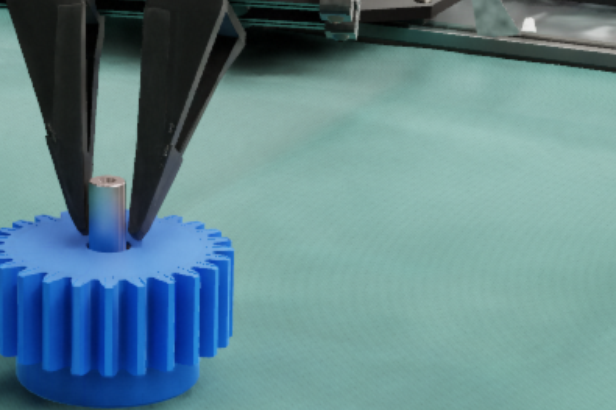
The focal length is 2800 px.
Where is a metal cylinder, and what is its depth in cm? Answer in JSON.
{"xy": [106, 226], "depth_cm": 89.7}
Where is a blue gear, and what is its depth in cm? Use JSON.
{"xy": [145, 354], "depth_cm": 87.7}
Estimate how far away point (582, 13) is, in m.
1.425
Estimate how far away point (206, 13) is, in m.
0.881
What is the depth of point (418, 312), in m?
0.981
